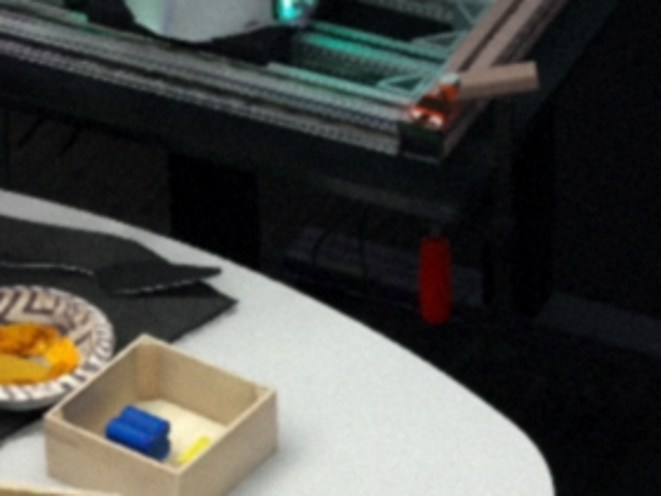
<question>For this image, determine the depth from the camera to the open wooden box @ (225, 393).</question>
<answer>Approx. 10.6 feet.</answer>
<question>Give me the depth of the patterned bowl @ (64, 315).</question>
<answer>Approx. 10.9 feet.</answer>
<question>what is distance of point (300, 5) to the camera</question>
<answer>Approx. 11.4 feet.</answer>
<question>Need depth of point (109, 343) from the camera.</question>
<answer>Approx. 10.8 feet.</answer>
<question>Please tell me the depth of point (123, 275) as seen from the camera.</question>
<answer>Approx. 11.2 feet.</answer>
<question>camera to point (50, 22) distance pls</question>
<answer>Approx. 11.5 feet.</answer>
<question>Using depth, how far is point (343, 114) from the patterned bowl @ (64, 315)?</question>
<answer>Approx. 0.9 feet.</answer>
